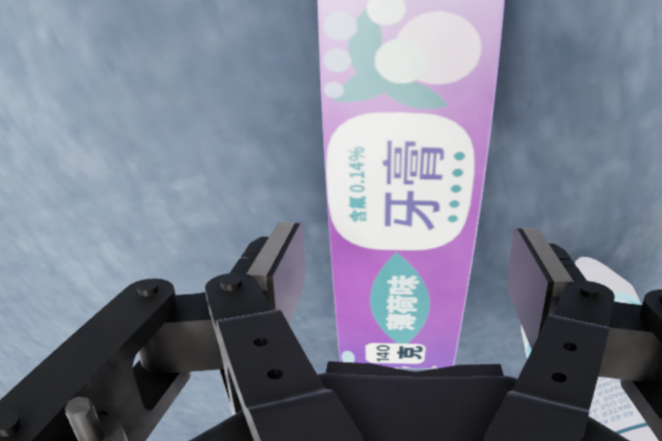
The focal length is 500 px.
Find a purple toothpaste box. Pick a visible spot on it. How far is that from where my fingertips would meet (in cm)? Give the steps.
Where the fingertips would meet: at (407, 256), depth ≈ 14.8 cm
Purple toothpaste box: at (399, 208), depth ≈ 16.9 cm
Ahead = object depth - fingertip depth = 16.9 - 14.8 = 2.1 cm
Right of the fingertips ≈ -0.2 cm
Down from the fingertips ≈ -1.2 cm
Total distance = sqrt(ahead^2 + right^2 + down^2) = sqrt(2.1^2 + (-0.2)^2 + (-1.2)^2) = 2.4 cm
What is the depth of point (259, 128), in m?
0.196
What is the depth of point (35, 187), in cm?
21.6
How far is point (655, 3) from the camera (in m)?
0.164
